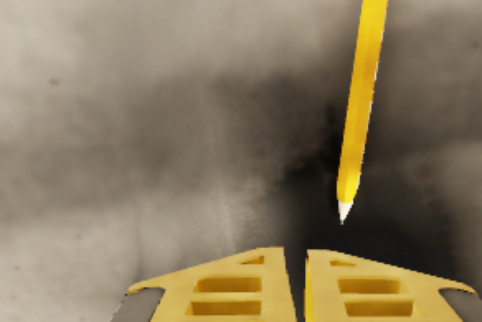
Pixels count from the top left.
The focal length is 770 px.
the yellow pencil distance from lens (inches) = 10
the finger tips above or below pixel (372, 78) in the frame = below
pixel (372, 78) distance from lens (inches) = 9
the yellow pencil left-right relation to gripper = right
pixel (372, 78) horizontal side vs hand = right
